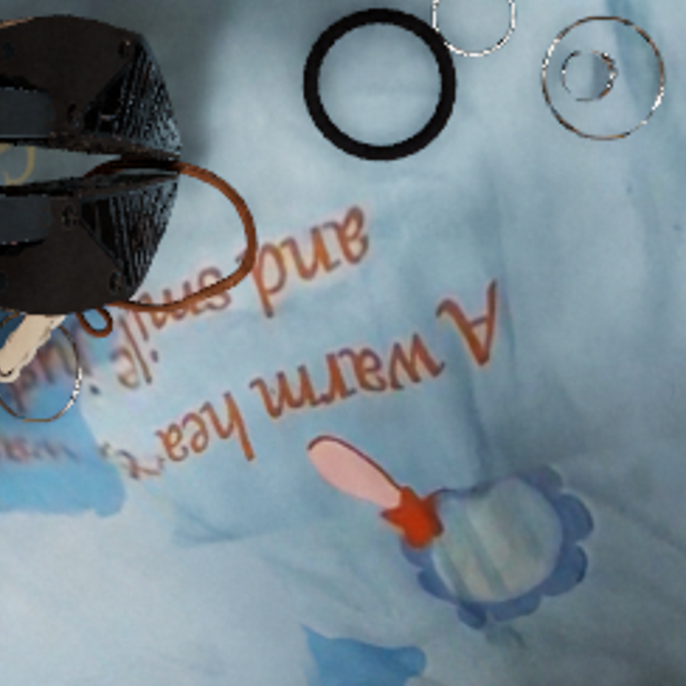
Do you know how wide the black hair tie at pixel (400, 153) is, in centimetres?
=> It measures about 5.4 cm.
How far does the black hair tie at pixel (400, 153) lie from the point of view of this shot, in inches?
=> About 9.6 in.
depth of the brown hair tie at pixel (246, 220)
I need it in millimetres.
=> I'd estimate 189 mm.
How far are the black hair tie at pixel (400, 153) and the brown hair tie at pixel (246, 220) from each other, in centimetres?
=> Approximately 7.4 cm.
